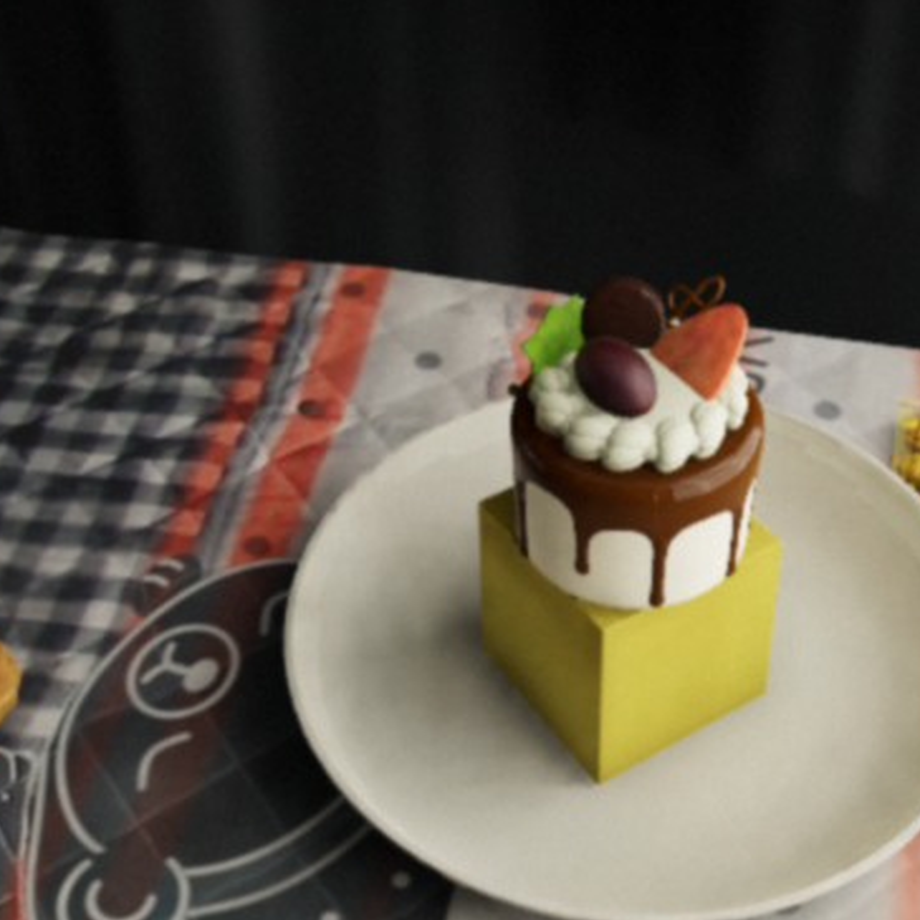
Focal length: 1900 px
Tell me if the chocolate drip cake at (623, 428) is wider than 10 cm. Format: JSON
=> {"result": false}
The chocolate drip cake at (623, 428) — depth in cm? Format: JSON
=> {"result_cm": 45.3}
